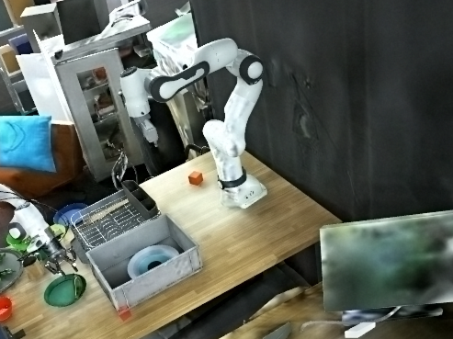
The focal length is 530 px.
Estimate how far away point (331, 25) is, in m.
1.867
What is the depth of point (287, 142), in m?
2.503
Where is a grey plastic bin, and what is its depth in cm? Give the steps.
Location: (139, 288)
Endpoints: (99, 284), (192, 238)
Apparent size = sqrt((192 - 99)^2 + (284 - 238)^2) = 104 px
Physical size ≈ 43.4 cm
Distance from the camera = focal length * physical size / apparent size = 530 * 43.4 / 104 = 221.2 cm
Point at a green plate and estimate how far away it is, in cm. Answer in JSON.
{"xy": [62, 287], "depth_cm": 226.8}
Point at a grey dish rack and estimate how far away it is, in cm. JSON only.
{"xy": [95, 210], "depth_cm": 253.8}
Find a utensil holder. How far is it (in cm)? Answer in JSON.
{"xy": [148, 213], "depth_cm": 231.8}
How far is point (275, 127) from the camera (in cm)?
253.6
